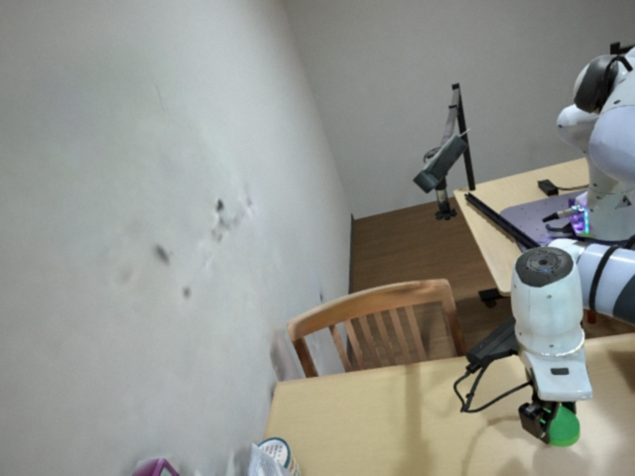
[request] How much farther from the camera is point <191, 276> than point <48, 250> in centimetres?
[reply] 31.6 cm
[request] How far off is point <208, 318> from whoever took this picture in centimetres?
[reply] 86.9 cm
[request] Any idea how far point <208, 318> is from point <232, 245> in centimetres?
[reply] 25.7 cm
